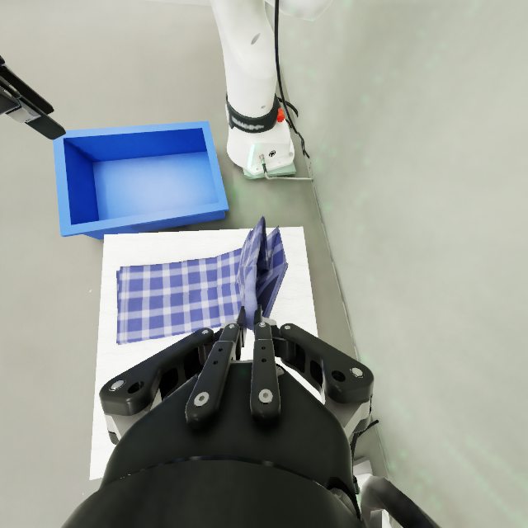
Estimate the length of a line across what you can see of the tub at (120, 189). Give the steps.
Physical span ≈ 27.9 cm
Edges: (136, 125), (145, 231)
Span in the image = √((145 - 136)² + (231 - 125)²) = 106 px
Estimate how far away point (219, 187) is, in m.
0.410
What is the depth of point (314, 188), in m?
0.535
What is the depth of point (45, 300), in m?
0.387
